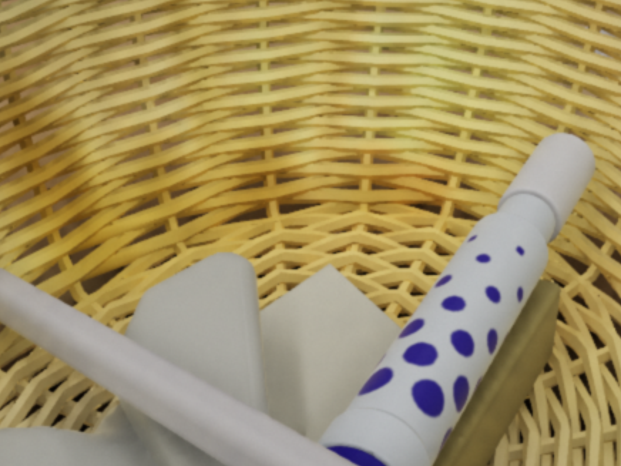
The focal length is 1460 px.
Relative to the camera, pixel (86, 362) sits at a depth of 0.21 metres.
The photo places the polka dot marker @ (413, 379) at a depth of 0.20 metres.
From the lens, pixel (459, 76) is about 0.30 metres away.
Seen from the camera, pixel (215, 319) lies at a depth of 0.22 metres.
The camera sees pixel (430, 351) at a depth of 0.21 metres.
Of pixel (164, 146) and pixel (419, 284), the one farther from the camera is pixel (164, 146).
